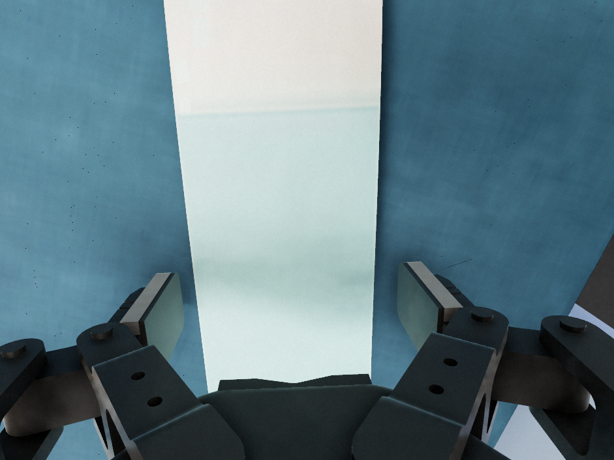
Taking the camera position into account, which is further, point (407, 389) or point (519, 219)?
point (519, 219)

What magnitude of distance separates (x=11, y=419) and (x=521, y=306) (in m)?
0.172

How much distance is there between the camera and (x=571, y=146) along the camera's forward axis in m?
0.150

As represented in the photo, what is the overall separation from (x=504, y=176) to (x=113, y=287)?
151 millimetres

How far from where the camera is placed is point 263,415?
0.241 feet

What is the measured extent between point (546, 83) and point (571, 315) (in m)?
0.398

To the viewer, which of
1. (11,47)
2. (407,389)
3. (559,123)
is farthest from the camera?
(559,123)

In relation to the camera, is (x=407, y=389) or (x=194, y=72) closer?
(x=407, y=389)

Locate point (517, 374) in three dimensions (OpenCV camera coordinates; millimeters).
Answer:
(49, 34, 99)

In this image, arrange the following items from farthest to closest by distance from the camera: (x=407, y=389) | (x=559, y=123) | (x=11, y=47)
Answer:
(x=559, y=123) > (x=11, y=47) > (x=407, y=389)

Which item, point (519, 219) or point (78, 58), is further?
point (519, 219)

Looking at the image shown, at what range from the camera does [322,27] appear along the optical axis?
0.407ft

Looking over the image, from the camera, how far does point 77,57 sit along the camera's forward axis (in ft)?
0.424

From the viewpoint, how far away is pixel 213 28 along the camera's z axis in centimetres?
12.8

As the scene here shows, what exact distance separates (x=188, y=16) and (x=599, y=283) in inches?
14.03

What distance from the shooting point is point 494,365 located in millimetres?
87

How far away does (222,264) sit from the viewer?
153 millimetres

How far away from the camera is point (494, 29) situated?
137 mm

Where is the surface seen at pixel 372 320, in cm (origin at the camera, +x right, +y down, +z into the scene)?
(2.5, 3.6, 16.4)

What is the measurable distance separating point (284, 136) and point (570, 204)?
0.109m

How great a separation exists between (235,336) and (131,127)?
0.088 m

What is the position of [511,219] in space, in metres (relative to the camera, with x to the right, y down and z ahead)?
(0.075, -0.004, 0.157)

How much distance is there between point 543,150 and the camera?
150 mm
